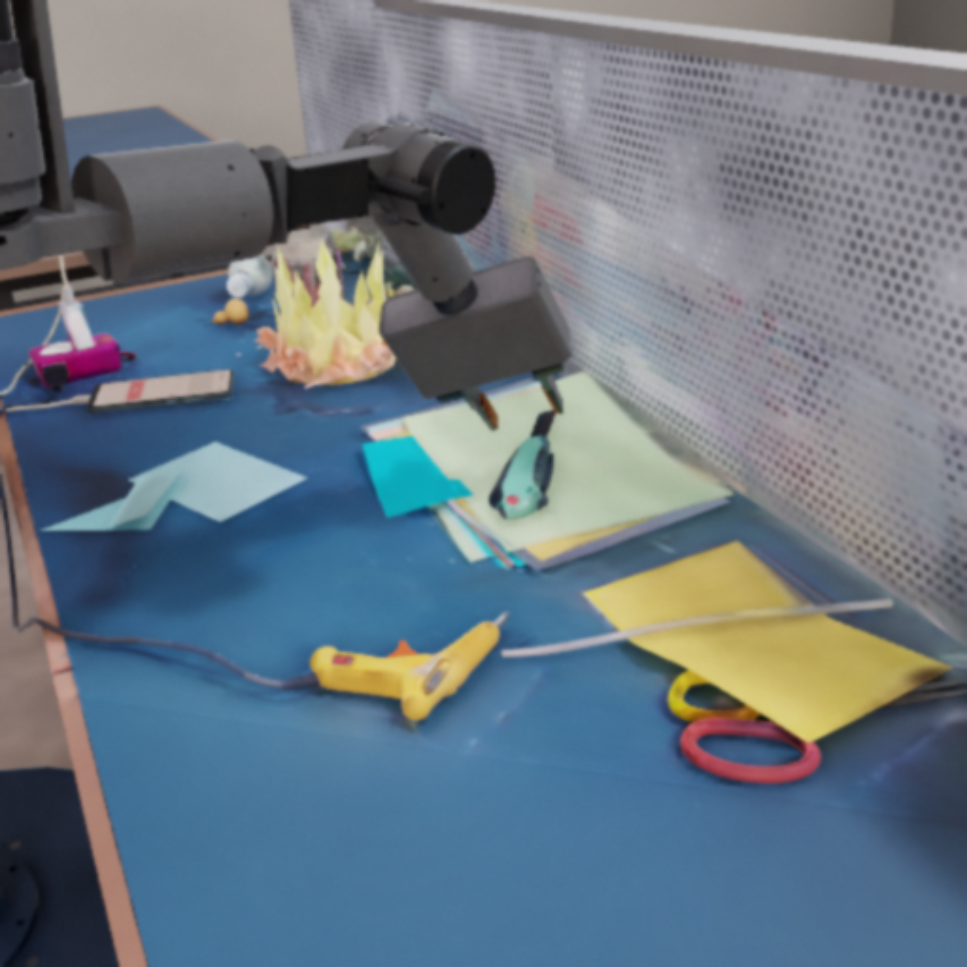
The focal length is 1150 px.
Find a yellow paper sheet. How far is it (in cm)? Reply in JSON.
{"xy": [805, 678], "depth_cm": 76.4}
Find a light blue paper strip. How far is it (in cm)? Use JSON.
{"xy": [159, 484], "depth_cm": 109.5}
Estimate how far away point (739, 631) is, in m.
0.814
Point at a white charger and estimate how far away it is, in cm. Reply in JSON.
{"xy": [76, 333], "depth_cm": 137.4}
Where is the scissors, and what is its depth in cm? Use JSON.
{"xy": [695, 754], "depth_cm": 71.1}
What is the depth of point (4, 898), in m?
1.267
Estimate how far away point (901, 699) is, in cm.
75.3
